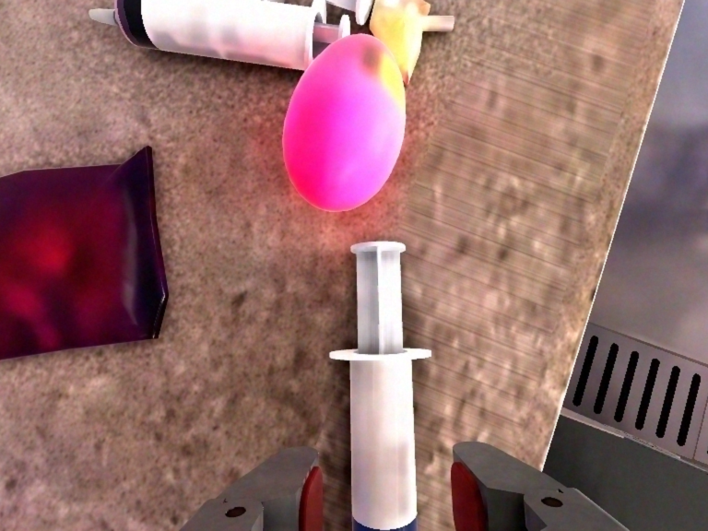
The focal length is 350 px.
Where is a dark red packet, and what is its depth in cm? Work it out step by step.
Pixel: (34, 275)
Endpoints: (31, 169), (57, 351)
Apparent size = sqrt((57 - 31)^2 + (351 - 169)^2) = 184 px
Real size: about 11.1 cm
Depth = focal length * real size / apparent size = 350 * 11.1 / 184 = 21.1 cm
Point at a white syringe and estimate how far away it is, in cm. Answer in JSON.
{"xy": [371, 474], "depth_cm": 16.6}
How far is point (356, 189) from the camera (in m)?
0.17
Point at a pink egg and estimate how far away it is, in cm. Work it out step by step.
Pixel: (334, 117)
Endpoints: (323, 210), (367, 34)
Apparent size = sqrt((367 - 323)^2 + (210 - 34)^2) = 181 px
Real size: about 9.0 cm
Depth = focal length * real size / apparent size = 350 * 9.0 / 181 = 17.4 cm
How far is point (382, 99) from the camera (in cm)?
16.6
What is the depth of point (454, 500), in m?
0.15
